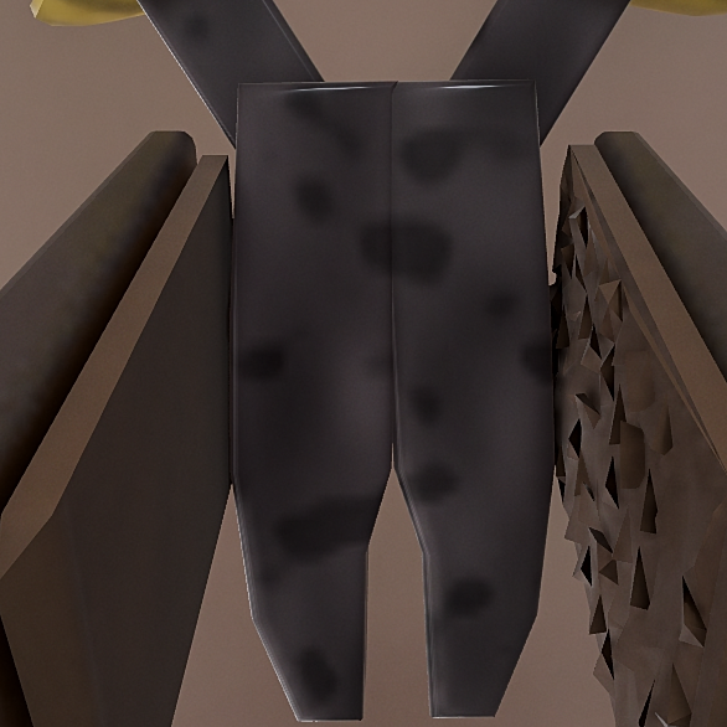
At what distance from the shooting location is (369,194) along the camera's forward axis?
7.8cm

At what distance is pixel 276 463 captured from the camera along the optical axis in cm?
8.1

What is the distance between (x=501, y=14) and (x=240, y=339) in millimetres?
31

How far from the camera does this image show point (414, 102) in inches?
3.02

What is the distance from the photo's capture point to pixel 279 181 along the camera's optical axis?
7.8 centimetres

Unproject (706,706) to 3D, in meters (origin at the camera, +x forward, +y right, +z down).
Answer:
(0.044, 0.015, 0.015)

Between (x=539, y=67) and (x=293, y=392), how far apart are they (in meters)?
0.03

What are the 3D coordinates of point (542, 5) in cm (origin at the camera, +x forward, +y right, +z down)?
(7.7, 1.3, -2.7)

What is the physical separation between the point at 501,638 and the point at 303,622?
1.6cm

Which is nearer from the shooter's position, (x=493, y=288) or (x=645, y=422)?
(x=645, y=422)

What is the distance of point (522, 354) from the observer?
0.261 ft

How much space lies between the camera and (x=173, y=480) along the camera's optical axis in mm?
62

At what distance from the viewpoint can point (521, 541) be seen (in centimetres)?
8.2

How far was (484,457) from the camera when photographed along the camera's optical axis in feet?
0.27

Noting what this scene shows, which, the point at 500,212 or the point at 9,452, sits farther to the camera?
the point at 500,212

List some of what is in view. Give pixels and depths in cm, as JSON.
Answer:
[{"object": "pliers", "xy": [350, 204], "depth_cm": 7.8}]
